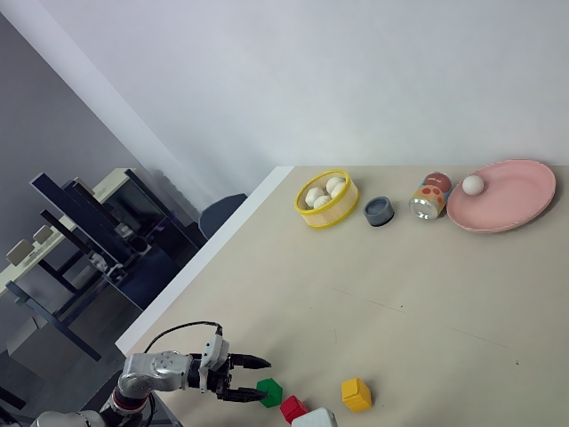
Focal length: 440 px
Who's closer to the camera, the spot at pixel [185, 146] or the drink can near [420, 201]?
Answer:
Going with the drink can near [420, 201].
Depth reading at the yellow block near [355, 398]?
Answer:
About 68.3 centimetres.
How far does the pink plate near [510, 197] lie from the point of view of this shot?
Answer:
Approximately 84.6 centimetres.
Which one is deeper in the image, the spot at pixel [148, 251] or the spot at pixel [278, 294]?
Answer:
My answer is the spot at pixel [148, 251].
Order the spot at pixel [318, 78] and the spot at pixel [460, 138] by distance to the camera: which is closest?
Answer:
The spot at pixel [460, 138] is closer.
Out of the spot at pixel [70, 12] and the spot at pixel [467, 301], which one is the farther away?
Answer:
The spot at pixel [70, 12] is more distant.
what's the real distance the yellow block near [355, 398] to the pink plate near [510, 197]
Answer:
I get 48.2 centimetres.
